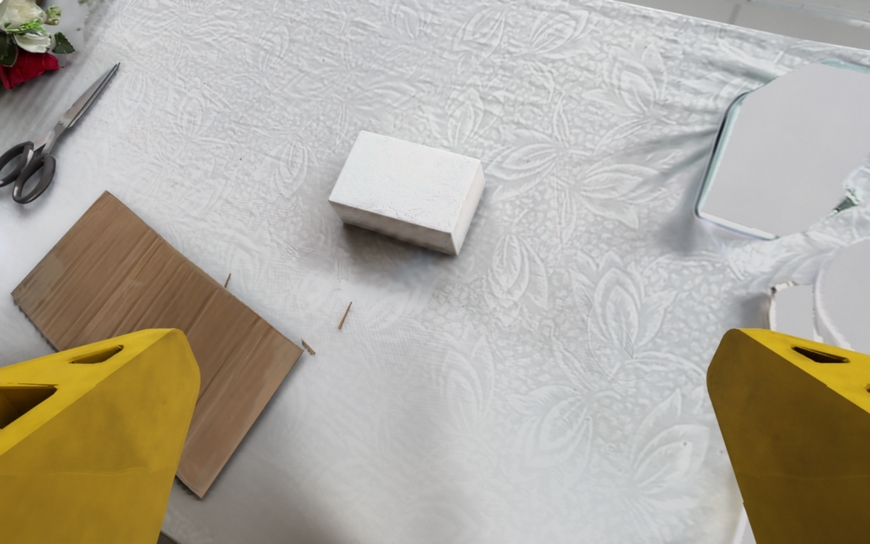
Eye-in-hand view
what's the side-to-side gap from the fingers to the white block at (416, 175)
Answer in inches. Left by 0.6 in
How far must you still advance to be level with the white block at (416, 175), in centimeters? 26.8 cm
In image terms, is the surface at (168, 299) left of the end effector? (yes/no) Yes
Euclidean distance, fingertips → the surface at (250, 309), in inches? 12.9 in
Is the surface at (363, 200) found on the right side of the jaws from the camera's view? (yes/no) No
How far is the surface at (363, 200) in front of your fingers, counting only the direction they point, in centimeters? 25.9 cm
